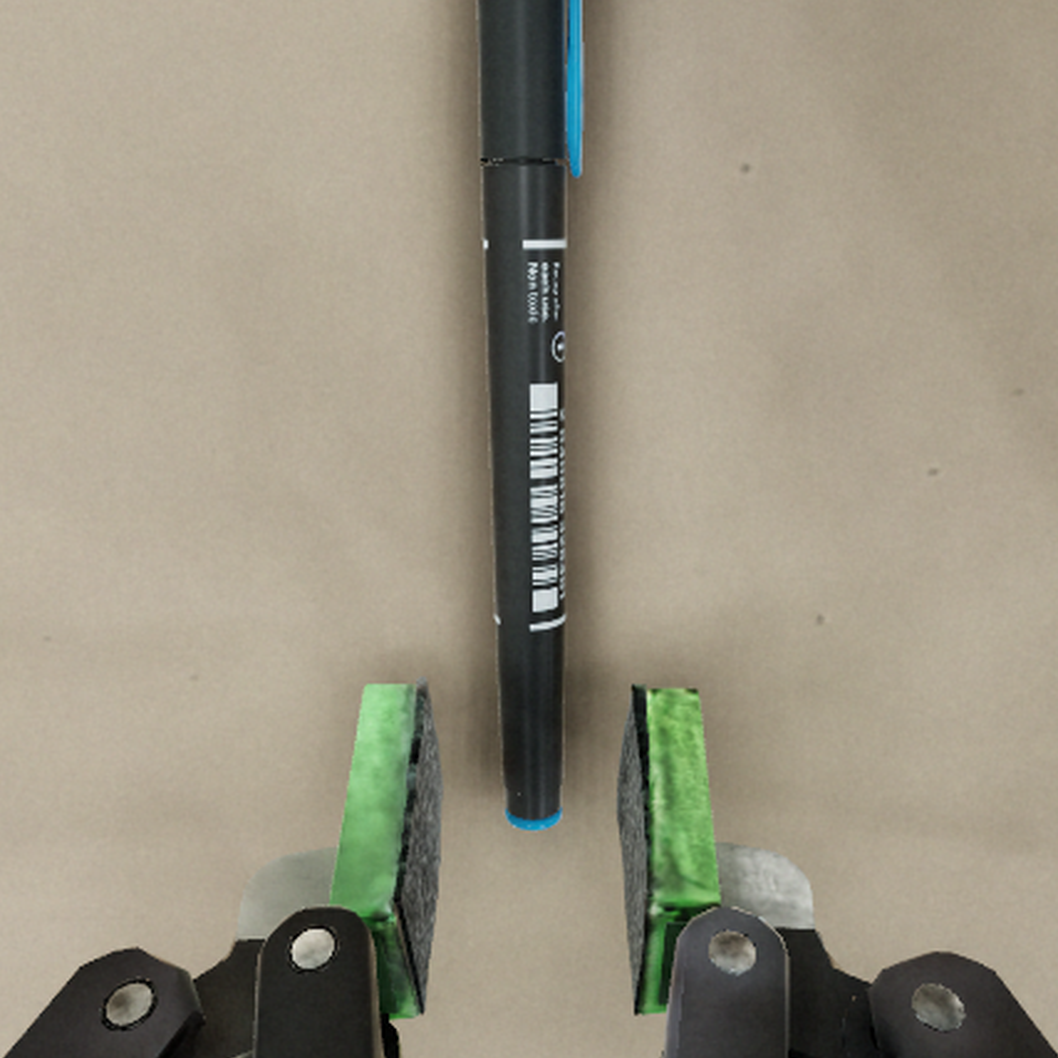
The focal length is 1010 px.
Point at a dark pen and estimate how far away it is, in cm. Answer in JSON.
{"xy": [529, 400], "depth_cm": 13.2}
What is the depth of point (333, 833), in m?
0.170
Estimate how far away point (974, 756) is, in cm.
16.5
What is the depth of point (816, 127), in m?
0.130
